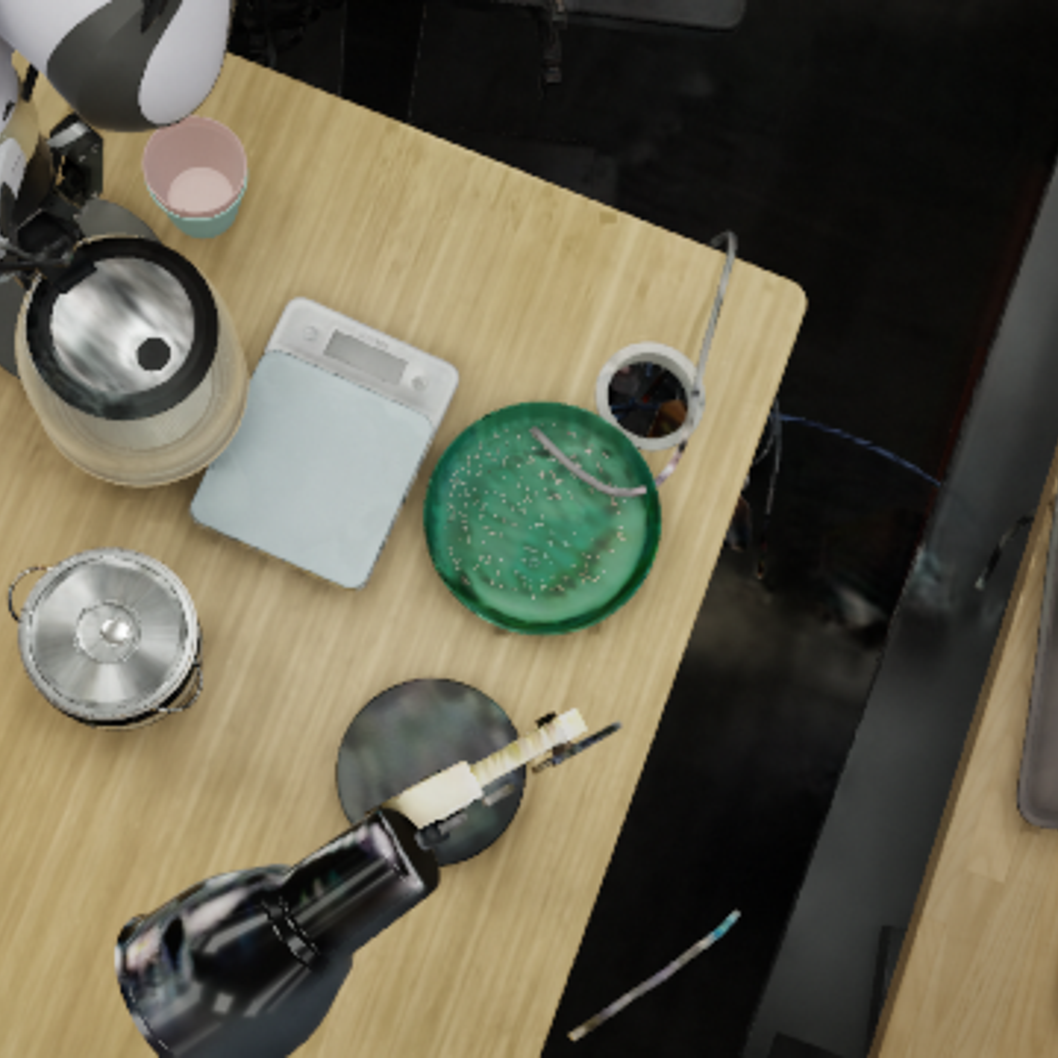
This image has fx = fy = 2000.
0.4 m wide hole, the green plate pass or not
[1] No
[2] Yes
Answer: 2
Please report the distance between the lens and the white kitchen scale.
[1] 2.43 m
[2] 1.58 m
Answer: 2
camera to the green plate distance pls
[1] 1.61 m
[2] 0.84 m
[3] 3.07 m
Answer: 1
